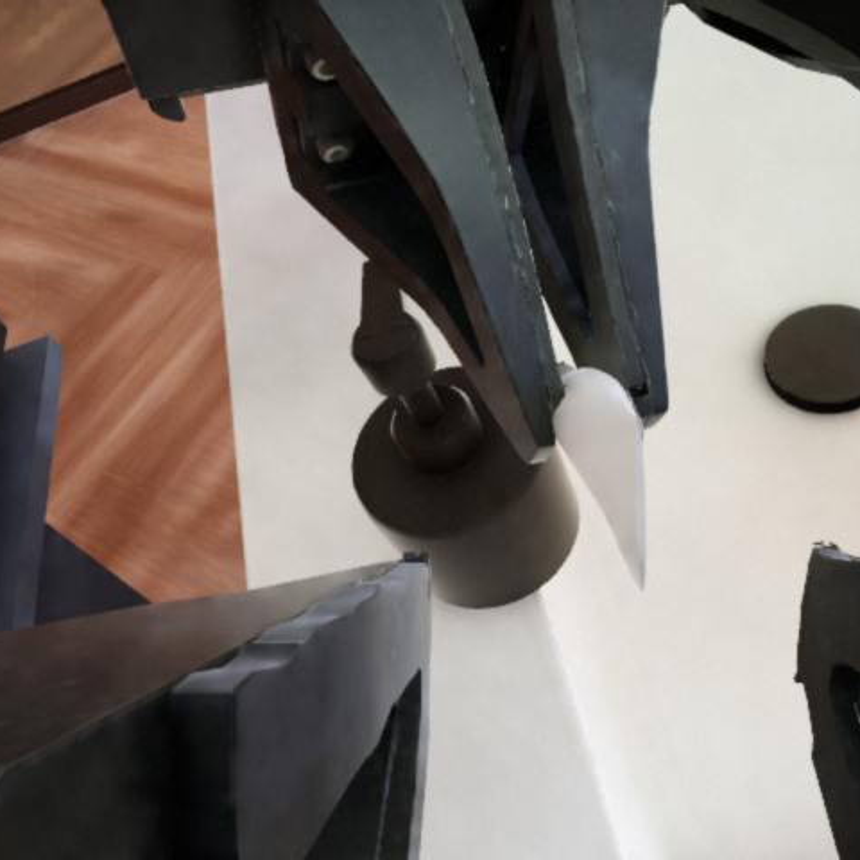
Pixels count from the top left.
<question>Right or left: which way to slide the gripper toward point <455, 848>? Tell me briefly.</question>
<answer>Point <455, 848> lies to the gripper's left.</answer>
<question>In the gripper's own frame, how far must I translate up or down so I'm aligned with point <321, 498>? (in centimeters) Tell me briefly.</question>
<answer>Go 10.1 centimeters down.</answer>
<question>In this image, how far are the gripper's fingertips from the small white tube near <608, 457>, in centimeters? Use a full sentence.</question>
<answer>The straight-line distance between the gripper tips and the small white tube near <608, 457> is 1.6 centimeters.</answer>
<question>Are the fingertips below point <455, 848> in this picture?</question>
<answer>No.</answer>
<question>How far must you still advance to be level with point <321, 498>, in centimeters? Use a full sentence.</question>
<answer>Only counting the approach direction, point <321, 498> is forward of the fingertip plane by 27.1 centimeters.</answer>
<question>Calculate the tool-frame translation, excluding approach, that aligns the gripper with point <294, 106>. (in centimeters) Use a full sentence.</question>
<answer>It's 4.4 centimeters left and 5.0 centimeters up in the gripper's frame.</answer>
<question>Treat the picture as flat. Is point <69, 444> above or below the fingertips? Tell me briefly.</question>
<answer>Point <69, 444> appears above the fingertips in the picture.</answer>
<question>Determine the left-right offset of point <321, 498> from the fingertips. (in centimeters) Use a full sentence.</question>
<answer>The arm's lateral step to align the jaws with point <321, 498> is 8.6 centimeters left.</answer>
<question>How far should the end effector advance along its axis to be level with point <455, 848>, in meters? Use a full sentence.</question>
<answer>Point <455, 848> lies ahead of the gripper tips, along the gripper axis, by 0.151 meters.</answer>
